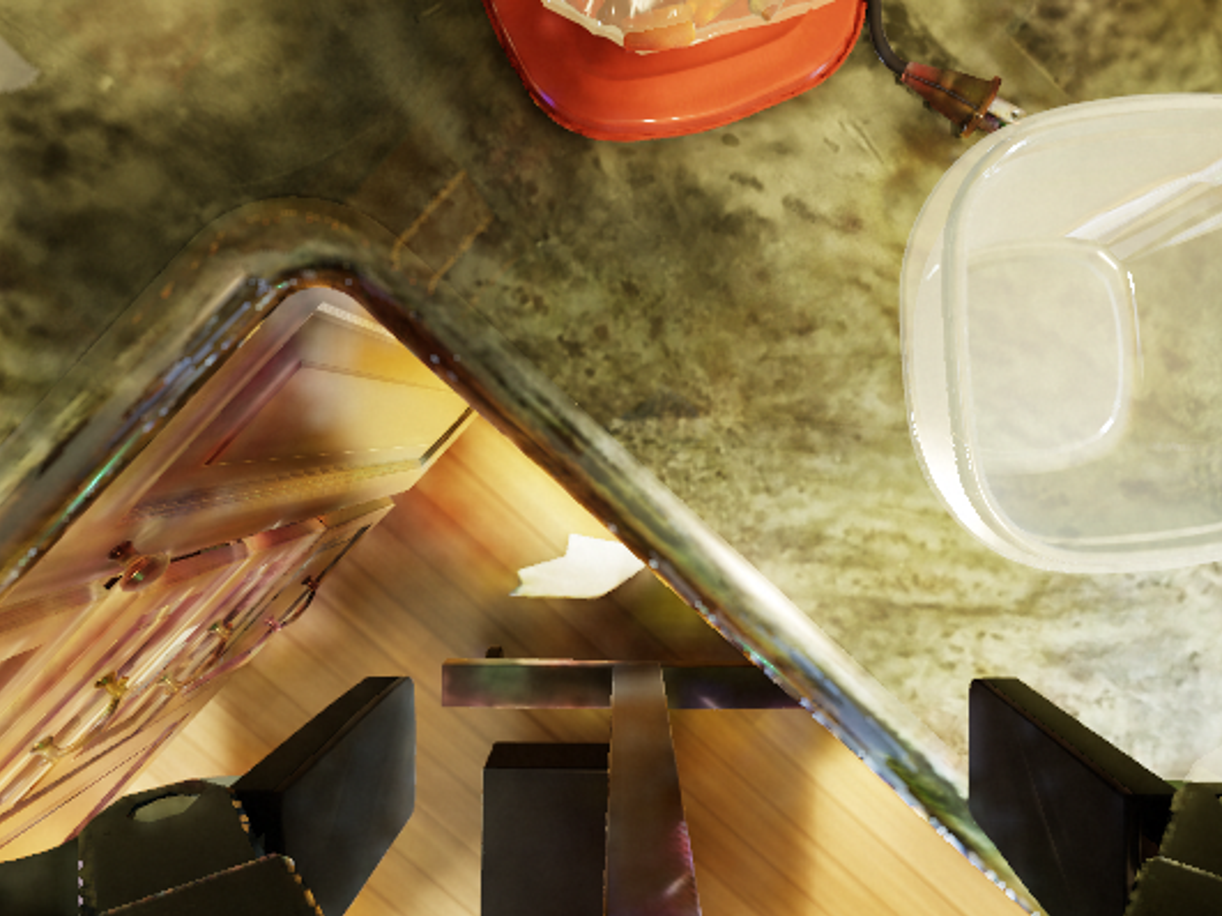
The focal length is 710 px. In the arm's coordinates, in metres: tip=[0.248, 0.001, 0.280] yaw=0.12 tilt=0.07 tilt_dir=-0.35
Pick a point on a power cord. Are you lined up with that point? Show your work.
Power cord: at (951, 102)
Where the gripper would land: (650, 531)
Error right in the image ≈ 0.127 m
Error up in the image ≈ 0.183 m
Image right, in the arm's axes = (cos(yaw), sin(yaw)) = (cos(0.12), sin(0.12)) = (0.993, 0.120)
Image up, in the arm's axes = (-sin(yaw), cos(yaw)) = (-0.120, 0.993)
Move = error right · image right + error up · image up = 0.127 · (0.993, 0.120) + 0.183 · (-0.120, 0.993) = (0.104, 0.197) m
New position = tip + move = (0.248, 0.001) + (0.104, 0.197) = (0.352, 0.198) m
Distance to move = √(0.104² + 0.197²) = 0.223 m
Lined up (within 0.02 m)? 0.223 ≥ 0.02, so no
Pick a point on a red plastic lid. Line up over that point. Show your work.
Red plastic lid: at (778, 54)
Where the gripper would land: (650, 531)
Error right in the image ≈ 0.054 m
Error up in the image ≈ 0.203 m
Image right, in the arm's axes = (cos(yaw), sin(yaw)) = (cos(0.12), sin(0.12)) = (0.993, 0.120)
Image up, in the arm's axes = (-sin(yaw), cos(yaw)) = (-0.120, 0.993)
Move = error right · image right + error up · image up = 0.054 · (0.993, 0.120) + 0.203 · (-0.120, 0.993) = (0.029, 0.208) m
New position = tip + move = (0.248, 0.001) + (0.029, 0.208) = (0.277, 0.209) m
Distance to move = √(0.029² + 0.208²) = 0.210 m
Already lined up (within 0.02 m)? 0.210 ≥ 0.02, so no
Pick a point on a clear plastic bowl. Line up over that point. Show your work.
Clear plastic bowl: at (1091, 350)
Where the gripper would land: (650, 531)
Error right in the image ≈ 0.200 m
Error up in the image ≈ 0.081 m
Image right, in the arm's axes = (cos(yaw), sin(yaw)) = (cos(0.12), sin(0.12)) = (0.993, 0.120)
Image up, in the arm's axes = (-sin(yaw), cos(yaw)) = (-0.120, 0.993)
Move = error right · image right + error up · image up = 0.200 · (0.993, 0.120) + 0.081 · (-0.120, 0.993) = (0.189, 0.104) m
New position = tip + move = (0.248, 0.001) + (0.189, 0.104) = (0.437, 0.105) m
Distance to move = √(0.189² + 0.104²) = 0.216 m
Already lined up (within 0.02 m)? 0.216 ≥ 0.02, so no
